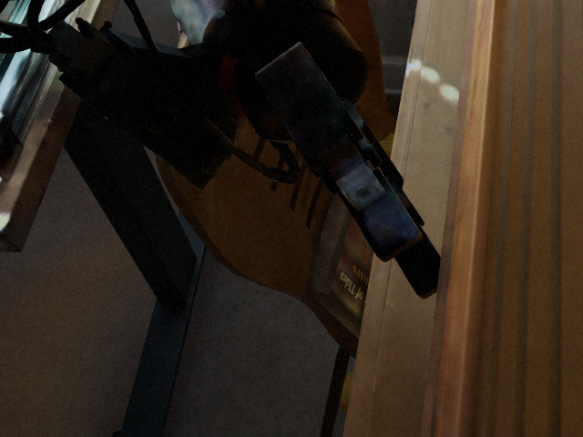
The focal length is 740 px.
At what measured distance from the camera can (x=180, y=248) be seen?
1201 millimetres

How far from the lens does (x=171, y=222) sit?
115.8 centimetres

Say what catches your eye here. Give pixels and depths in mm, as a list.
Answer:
- long wooden desk panel (473, 168): 370 mm

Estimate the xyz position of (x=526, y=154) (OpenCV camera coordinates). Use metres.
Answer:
(0.105, -0.029, 0.329)

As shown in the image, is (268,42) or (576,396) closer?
(576,396)

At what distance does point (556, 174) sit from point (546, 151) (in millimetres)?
16

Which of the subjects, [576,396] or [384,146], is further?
[384,146]

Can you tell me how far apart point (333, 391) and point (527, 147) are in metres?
0.615

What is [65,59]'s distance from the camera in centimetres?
35.8

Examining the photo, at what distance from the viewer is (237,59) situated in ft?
1.308

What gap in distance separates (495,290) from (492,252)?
2.3cm

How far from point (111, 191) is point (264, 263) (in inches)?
14.68

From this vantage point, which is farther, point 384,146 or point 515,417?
point 384,146

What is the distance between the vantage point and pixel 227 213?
63.3 cm

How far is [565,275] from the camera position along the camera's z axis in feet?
0.861

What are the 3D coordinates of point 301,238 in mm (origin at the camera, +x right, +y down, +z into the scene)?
(11, 20, 751)

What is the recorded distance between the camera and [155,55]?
15.28 inches

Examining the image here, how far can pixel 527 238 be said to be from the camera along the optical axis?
0.995ft
